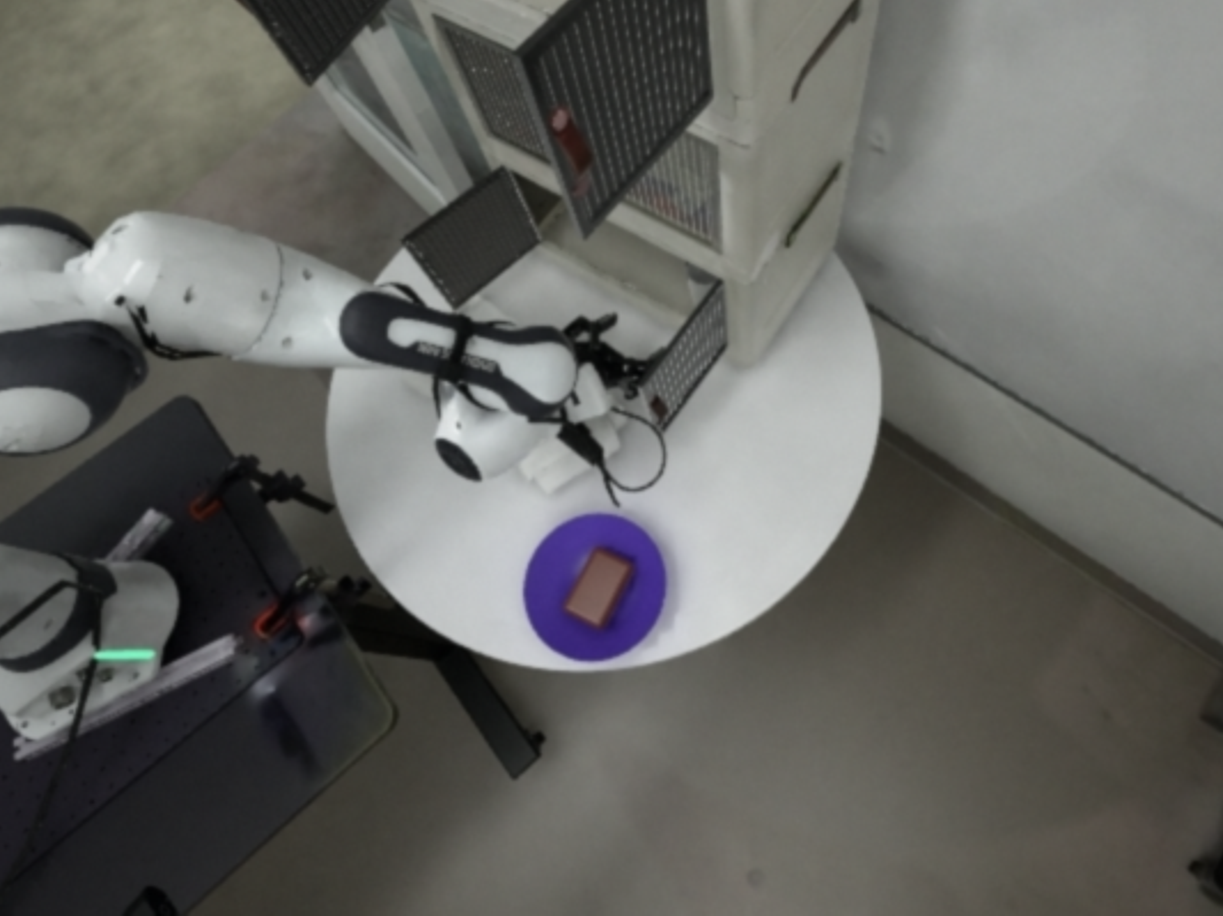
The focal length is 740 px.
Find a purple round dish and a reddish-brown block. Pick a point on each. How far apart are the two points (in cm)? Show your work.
Purple round dish: at (558, 554), depth ≈ 107.9 cm
Reddish-brown block: at (604, 591), depth ≈ 104.2 cm
Gap in the image plane ≈ 8.3 cm
Depth gap = 107.9 - 104.2 = 3.7 cm
Straight-line distance = sqrt(gap in the image plane^2 + depth gap^2) = sqrt(8.3^2 + 3.7^2) = 9.1 cm
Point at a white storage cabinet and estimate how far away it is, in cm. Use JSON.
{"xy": [593, 51], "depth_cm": 51.5}
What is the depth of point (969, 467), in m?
1.721
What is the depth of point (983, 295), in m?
1.182
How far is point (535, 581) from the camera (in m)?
1.053
